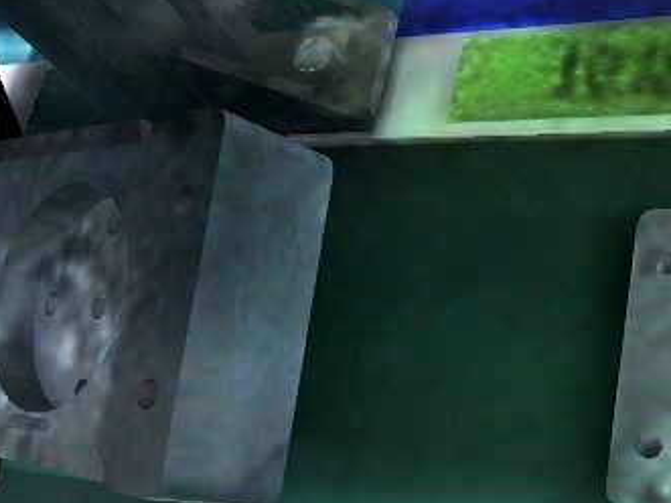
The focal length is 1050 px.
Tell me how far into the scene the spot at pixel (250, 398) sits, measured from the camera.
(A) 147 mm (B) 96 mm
A
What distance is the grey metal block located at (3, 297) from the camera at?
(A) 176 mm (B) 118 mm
A
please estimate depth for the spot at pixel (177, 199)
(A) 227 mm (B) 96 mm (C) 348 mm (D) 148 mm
D
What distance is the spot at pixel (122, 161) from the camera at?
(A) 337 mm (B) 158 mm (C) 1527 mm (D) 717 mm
B
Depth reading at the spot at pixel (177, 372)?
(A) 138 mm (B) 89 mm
A
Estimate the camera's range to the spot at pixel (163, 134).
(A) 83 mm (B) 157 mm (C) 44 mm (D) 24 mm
B
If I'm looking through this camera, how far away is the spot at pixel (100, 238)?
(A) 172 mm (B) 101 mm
A
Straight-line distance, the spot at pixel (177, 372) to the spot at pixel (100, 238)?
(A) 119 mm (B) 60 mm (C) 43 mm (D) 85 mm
C
